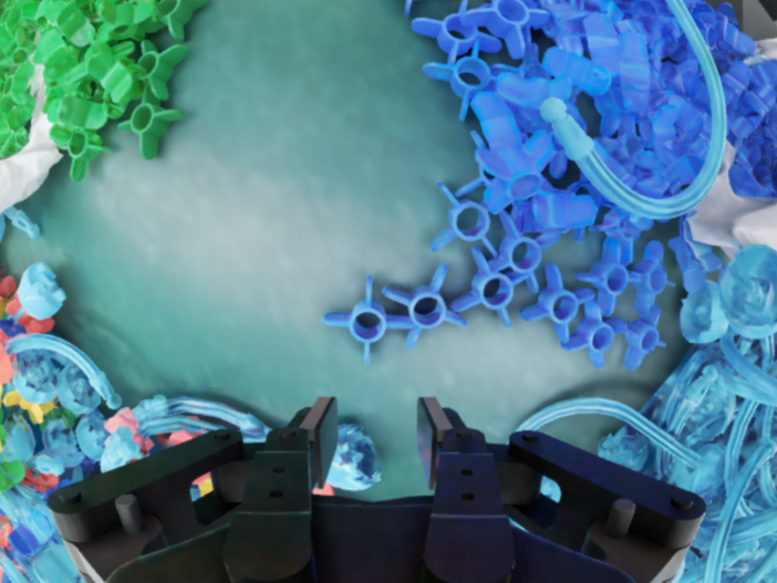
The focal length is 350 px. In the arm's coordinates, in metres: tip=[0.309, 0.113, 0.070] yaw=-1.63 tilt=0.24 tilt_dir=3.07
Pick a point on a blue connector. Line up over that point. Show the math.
Blue connector: at (343, 320)
Spot straight below the gripper: (379, 335)
Error right in the image ≈ -0.021 m
Error up in the image ≈ 0.015 m
Image right, in the arm's axes = (cos(yaw), sin(yaw)) = (cos(-1.63), sin(-1.63)) = (-0.059, -0.998)
Image up, in the arm's axes = (-sin(yaw), cos(yaw)) = (0.998, -0.059)
Move = error right × image right + error up × image up = -0.021 × (-0.059, -0.998) + 0.015 × (0.998, -0.059) = (0.016, 0.020) m
New position = tip + move = (0.309, 0.113) + (0.016, 0.020) = (0.325, 0.133) m
Length of the move = √(0.016² + 0.020²) = 0.026 m
Lined up to begin with (within 0.02 m)? 0.026 ≥ 0.02, so no
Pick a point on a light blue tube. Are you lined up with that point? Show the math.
Light blue tube: at (588, 160)
Spot straight below the gripper: (379, 335)
Error right in the image ≈ 0.098 m
Error up in the image ≈ 0.109 m
Image right, in the arm's axes = (cos(yaw), sin(yaw)) = (cos(-1.63), sin(-1.63)) = (-0.059, -0.998)
Image up, in the arm's axes = (-sin(yaw), cos(yaw)) = (0.998, -0.059)
Move = error right × image right + error up × image up = 0.098 × (-0.059, -0.998) + 0.109 × (0.998, -0.059) = (0.103, -0.104) m
New position = tip + move = (0.309, 0.113) + (0.103, -0.104) = (0.412, 0.009) m
Length of the move = √(0.103² + (-0.104)²) = 0.146 m
Lined up (within 0.02 m)? 0.146 ≥ 0.02, so no
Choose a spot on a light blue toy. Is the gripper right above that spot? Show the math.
Light blue toy: at (351, 431)
Spot straight below the gripper: (379, 335)
Error right in the image ≈ -0.021 m
Error up in the image ≈ -0.074 m
Image right, in the arm's axes = (cos(yaw), sin(yaw)) = (cos(-1.63), sin(-1.63)) = (-0.059, -0.998)
Image up, in the arm's axes = (-sin(yaw), cos(yaw)) = (0.998, -0.059)
Move = error right × image right + error up × image up = -0.021 × (-0.059, -0.998) + (-0.074) × (0.998, -0.059) = (-0.073, 0.025) m
New position = tip + move = (0.309, 0.113) + (-0.073, 0.025) = (0.236, 0.138) m
Length of the move = √((-0.073)² + 0.025²) = 0.077 m
Lined up (within 0.02 m)? 0.077 ≥ 0.02, so no
